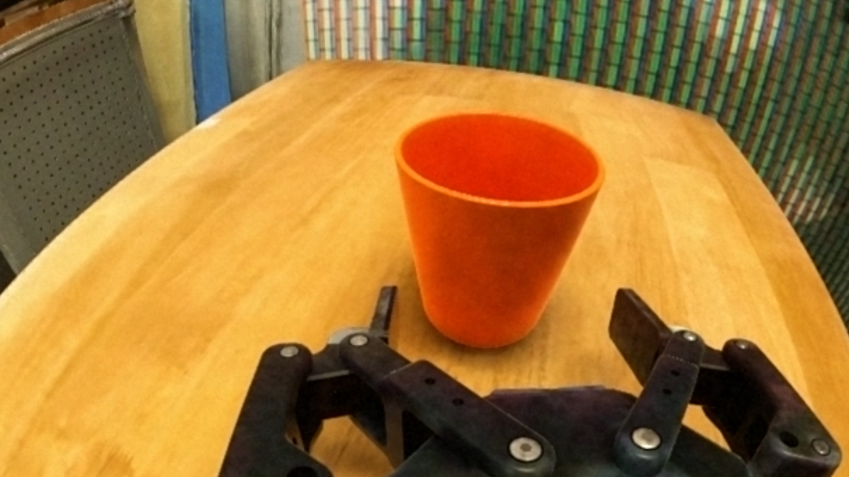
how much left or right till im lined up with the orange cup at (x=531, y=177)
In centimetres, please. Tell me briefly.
For the orange cup: 1.5 centimetres right.

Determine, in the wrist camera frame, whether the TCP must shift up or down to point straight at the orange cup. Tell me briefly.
In the picture, up.

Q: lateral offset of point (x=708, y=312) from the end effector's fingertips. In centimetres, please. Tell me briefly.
12.5 centimetres right or so.

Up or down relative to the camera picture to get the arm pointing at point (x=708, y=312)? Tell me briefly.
Down, in the camera frame.

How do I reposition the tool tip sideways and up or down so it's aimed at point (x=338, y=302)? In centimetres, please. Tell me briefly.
The move is 7.7 centimetres left and 1.8 centimetres down.

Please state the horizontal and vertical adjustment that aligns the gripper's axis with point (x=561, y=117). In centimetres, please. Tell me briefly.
You'd go 10.1 centimetres right and 6.6 centimetres up.

